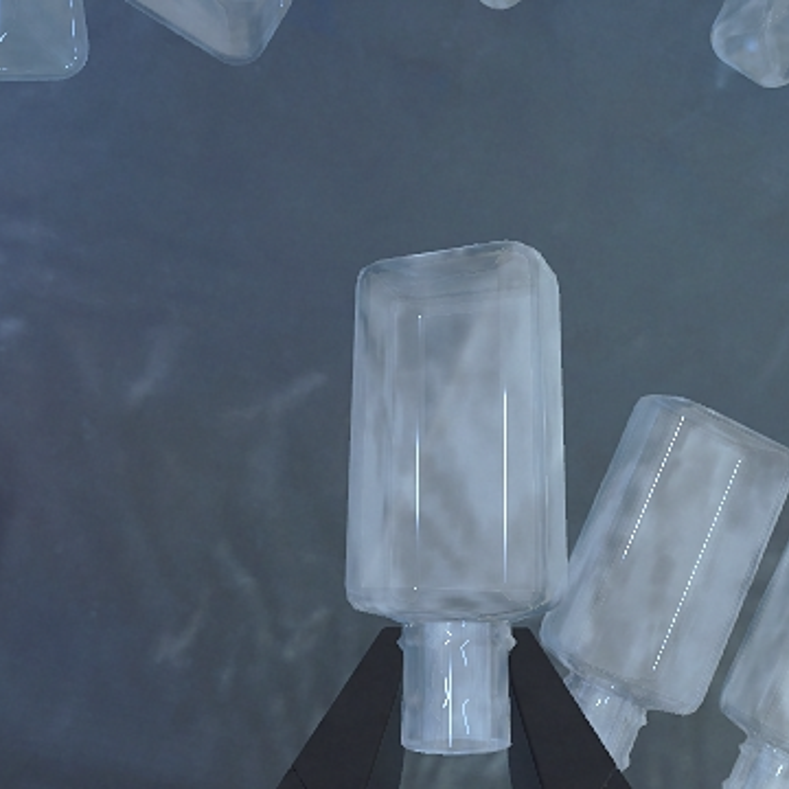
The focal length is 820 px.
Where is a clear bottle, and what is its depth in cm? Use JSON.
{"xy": [435, 430], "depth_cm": 13.2}
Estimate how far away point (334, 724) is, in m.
0.12
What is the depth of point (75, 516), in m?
0.16
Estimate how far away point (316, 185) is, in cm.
17.2
